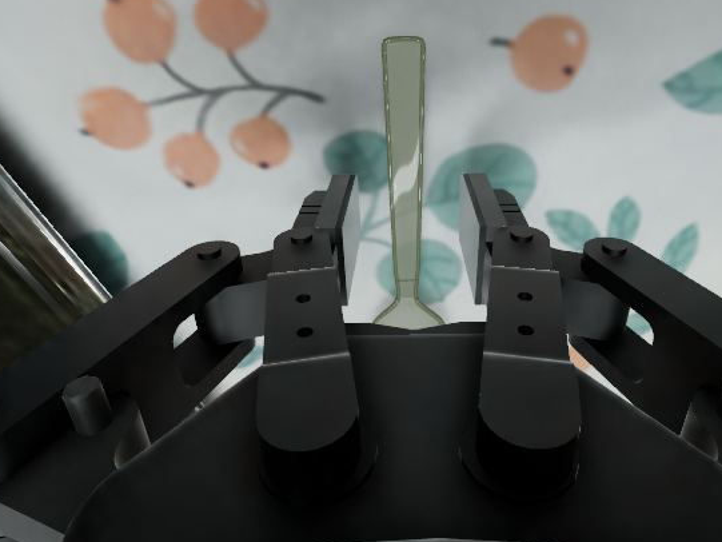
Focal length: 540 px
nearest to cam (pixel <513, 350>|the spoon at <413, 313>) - Pixel <513, 350>
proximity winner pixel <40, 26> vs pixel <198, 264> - Pixel <198, 264>
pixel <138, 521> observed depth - 6.5 centimetres
